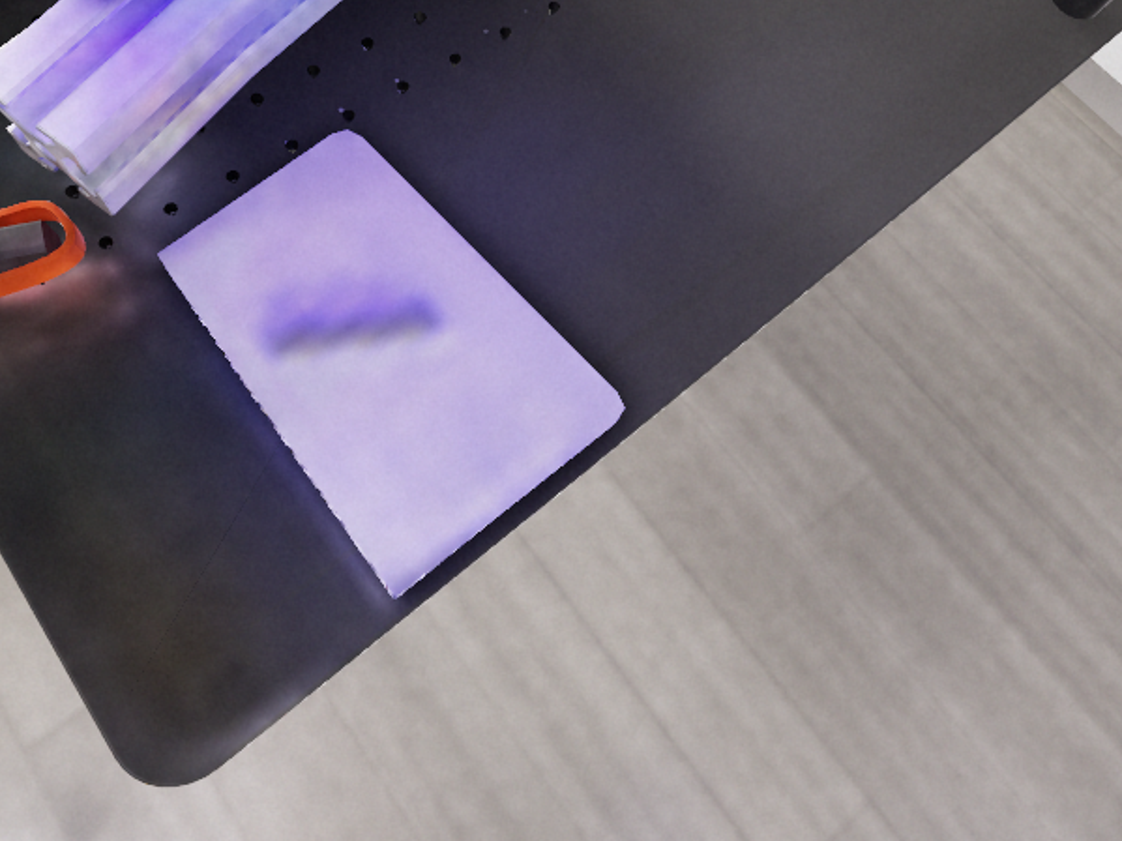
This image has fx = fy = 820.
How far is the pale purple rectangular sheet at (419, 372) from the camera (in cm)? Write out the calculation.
Actual size ≈ 15.5 cm
Edges: (279, 170), (512, 505)
Size in pixels = √((512 − 279)² + (505 − 170)²) = 408 px
Depth = focal length × actual size ÷ size in pixels = 820 × 15.5 ÷ 408 = 31.2 cm
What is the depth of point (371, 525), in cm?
27.0
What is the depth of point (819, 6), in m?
0.389
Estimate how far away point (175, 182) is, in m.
0.325
